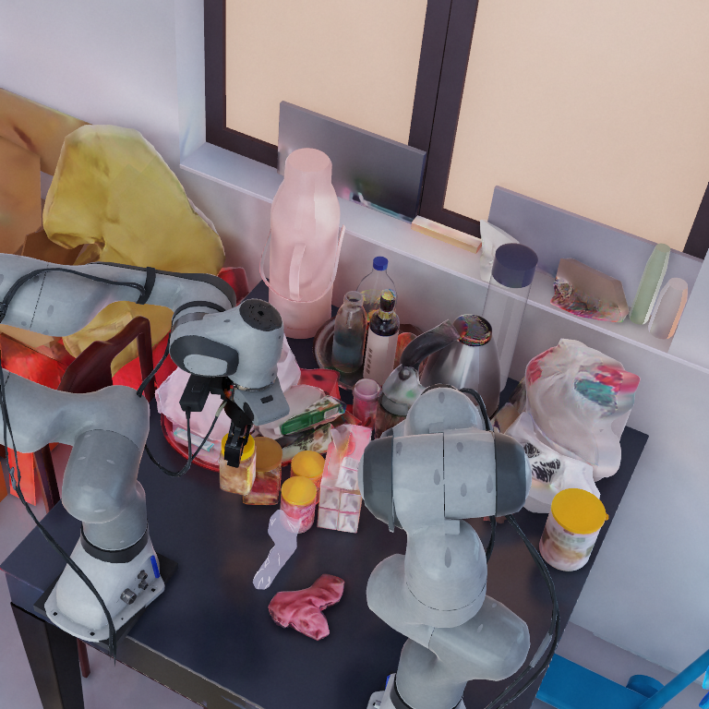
Input: Estimate how far the yellow lid jar at pixel (245, 479) lies from the dark wooden chair at pixel (96, 371) in the physical scene. Use cm.
Output: 42 cm.
Input: How far does the camera sit from the surface at (597, 493)? Use cm.
Output: 221 cm.
Input: Report the depth value at the yellow lid canister at pixel (566, 557). Use cm.
Output: 211 cm.
Input: How far off is the glass bottle at pixel (354, 345) from whoever took this picture? Use cm.
Output: 241 cm.
Input: Guess how far the pink pitcher at pixel (297, 290) is from the lens. Use cm.
Output: 237 cm.
